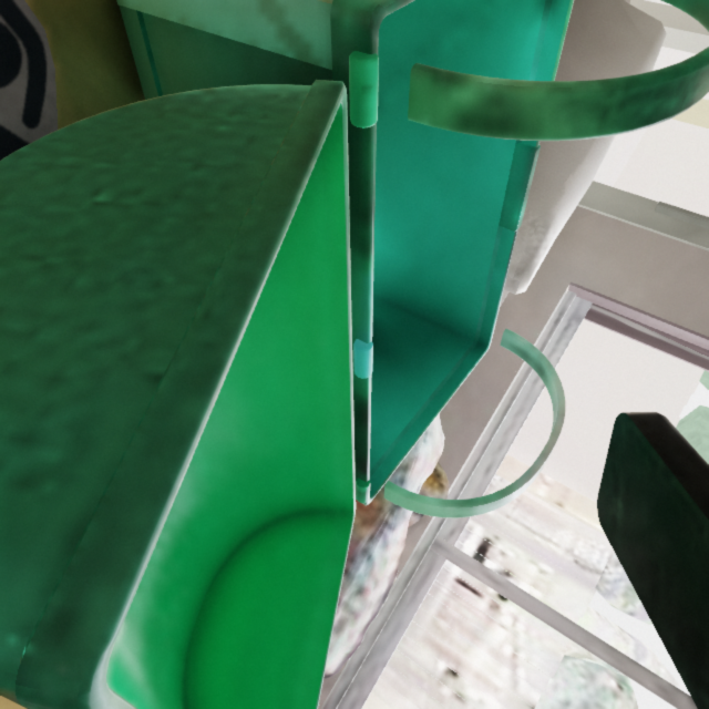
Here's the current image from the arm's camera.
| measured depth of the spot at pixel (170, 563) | 129 mm |
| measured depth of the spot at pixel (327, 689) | 1517 mm |
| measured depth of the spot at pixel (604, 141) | 1537 mm |
